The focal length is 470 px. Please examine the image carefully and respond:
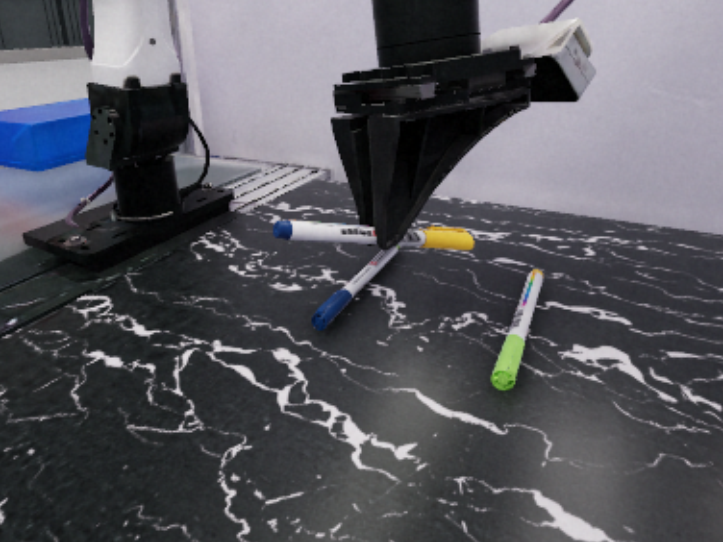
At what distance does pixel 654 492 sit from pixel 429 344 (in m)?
0.127

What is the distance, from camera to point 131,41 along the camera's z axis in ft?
1.144

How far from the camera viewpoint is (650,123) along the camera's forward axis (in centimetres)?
50.8

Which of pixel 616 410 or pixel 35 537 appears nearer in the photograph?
pixel 35 537

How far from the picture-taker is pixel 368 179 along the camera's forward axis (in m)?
0.274

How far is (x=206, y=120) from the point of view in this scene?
30.53 inches

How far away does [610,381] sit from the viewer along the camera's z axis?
30.4 cm

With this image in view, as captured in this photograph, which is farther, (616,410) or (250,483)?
(616,410)

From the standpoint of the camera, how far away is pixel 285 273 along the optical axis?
407 millimetres

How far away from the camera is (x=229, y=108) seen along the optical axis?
2.438ft

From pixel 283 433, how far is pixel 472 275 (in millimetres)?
216

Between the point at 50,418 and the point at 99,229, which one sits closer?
the point at 50,418

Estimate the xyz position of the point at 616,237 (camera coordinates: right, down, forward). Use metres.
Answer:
(0.234, -0.038, 0.483)

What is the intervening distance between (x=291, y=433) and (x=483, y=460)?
0.093 metres

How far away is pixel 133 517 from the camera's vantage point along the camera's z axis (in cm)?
21.2

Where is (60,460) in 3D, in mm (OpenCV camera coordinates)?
(-150, 92, 234)

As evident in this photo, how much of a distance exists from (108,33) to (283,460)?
0.354 meters
